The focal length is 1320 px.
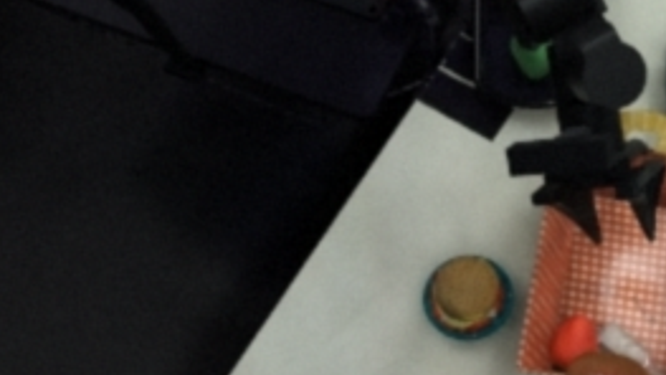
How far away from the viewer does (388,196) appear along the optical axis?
151.8 cm

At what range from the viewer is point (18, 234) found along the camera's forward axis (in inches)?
97.36

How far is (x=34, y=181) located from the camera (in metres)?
2.510

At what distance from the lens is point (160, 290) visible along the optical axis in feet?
7.821

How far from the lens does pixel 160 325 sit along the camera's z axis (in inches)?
92.84

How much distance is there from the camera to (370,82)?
1.608 m
